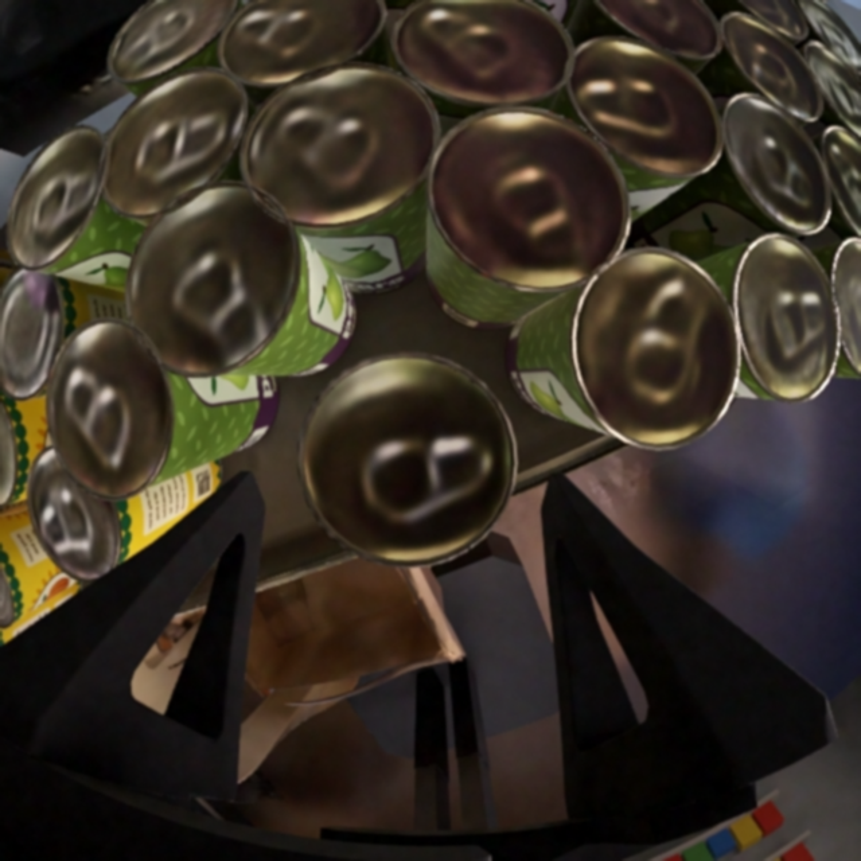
**Question:** Tell me whether the spot at (x=665, y=413) is left or right of the end effector.
**Answer:** right

**Question:** Tell me whether the green can @ (x=241, y=308) is left or right of the end effector.
**Answer:** left

**Question:** Tell me whether the spot at (x=596, y=288) is left or right of the end effector.
**Answer:** right

**Question:** Tell me whether the spot at (x=152, y=191) is left or right of the end effector.
**Answer:** left

**Question:** From the fingertips, how far forward (along the gripper axis) is the spot at (x=665, y=413) (inches)? Number only.
**Answer:** 0.7

